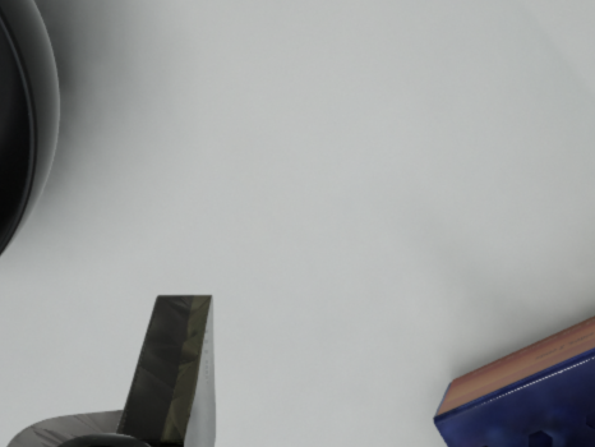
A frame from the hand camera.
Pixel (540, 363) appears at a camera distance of 402 mm.
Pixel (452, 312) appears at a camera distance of 431 mm.
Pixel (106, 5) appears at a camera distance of 435 mm.
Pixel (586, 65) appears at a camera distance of 387 mm.
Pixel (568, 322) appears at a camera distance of 418 mm.
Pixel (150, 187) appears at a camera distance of 455 mm.
